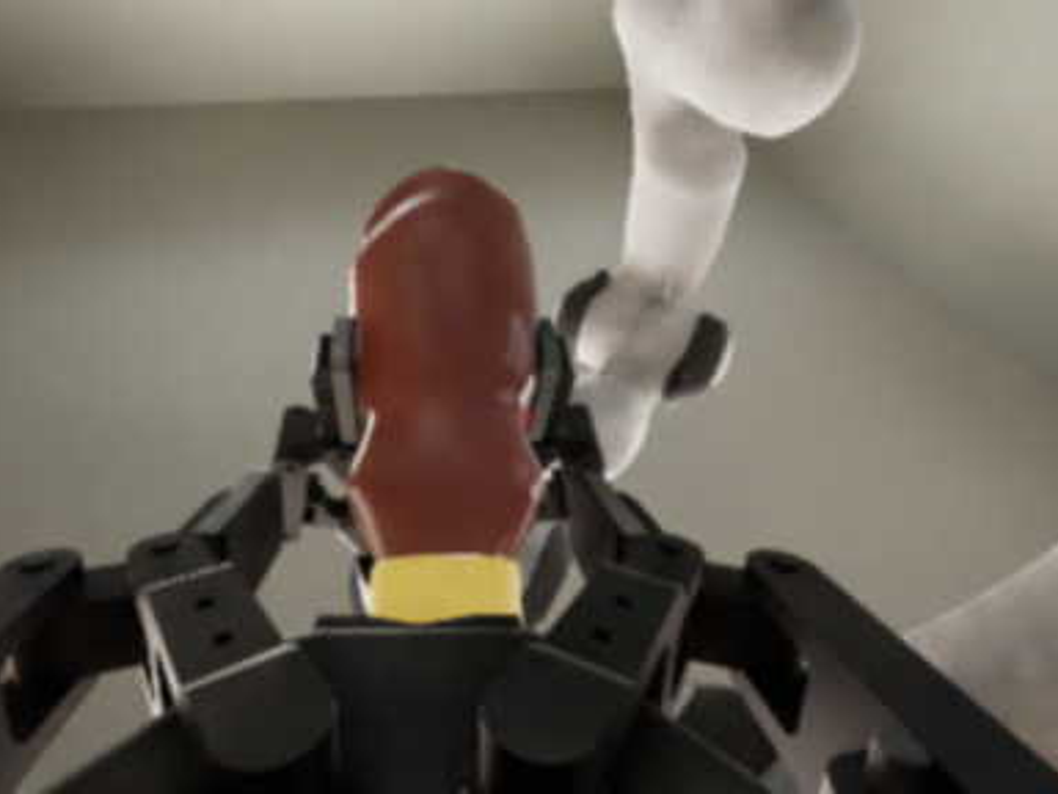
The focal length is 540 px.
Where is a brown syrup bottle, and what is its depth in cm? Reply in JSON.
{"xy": [436, 390], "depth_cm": 14.2}
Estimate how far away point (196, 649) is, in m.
0.07
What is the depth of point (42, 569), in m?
0.09
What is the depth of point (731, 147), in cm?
55.1
